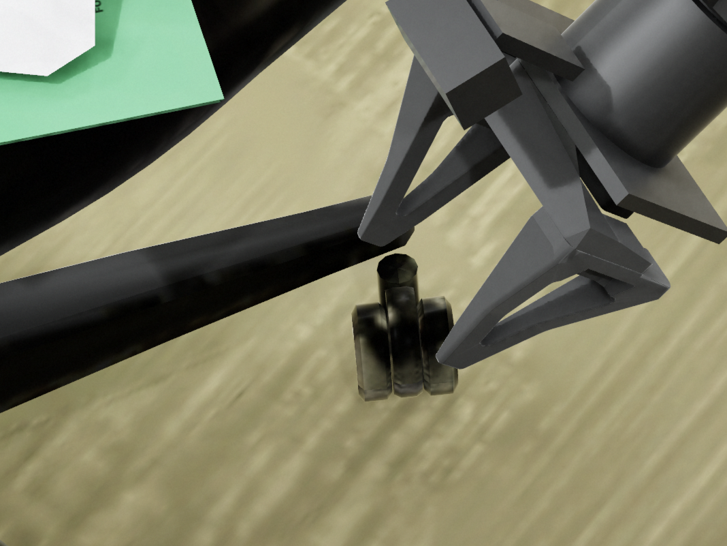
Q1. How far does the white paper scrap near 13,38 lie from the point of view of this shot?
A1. About 47.9in

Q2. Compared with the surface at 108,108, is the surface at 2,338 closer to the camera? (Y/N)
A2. N

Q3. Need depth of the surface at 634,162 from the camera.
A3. About 43.5in

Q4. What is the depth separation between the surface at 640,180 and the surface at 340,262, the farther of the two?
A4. About 25.4in

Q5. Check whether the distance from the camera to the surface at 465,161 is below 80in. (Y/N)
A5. Y

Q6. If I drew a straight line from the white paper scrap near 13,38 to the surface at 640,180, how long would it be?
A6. About 10.2in

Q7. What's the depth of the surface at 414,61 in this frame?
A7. About 44.9in

